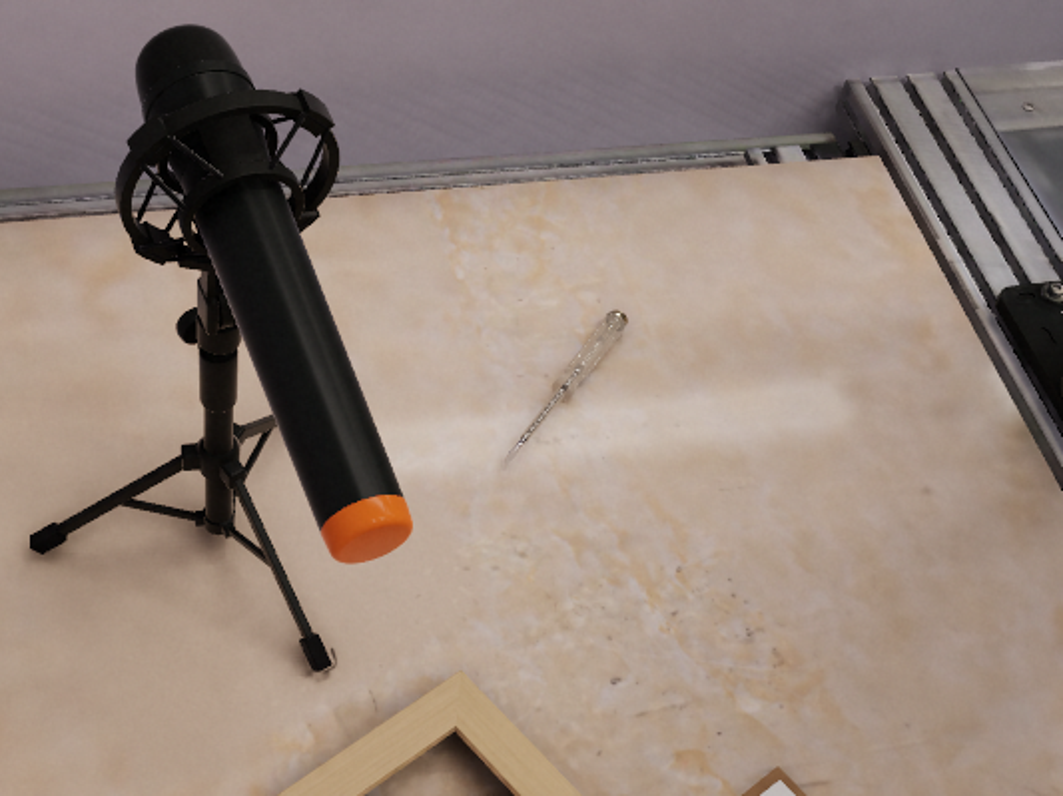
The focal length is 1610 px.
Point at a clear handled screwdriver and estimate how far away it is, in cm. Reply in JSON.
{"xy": [599, 350], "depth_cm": 97.2}
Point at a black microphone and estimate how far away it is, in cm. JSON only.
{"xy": [250, 230], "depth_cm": 63.0}
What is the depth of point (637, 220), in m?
1.064
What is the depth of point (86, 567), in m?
0.855
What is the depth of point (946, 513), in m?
0.934
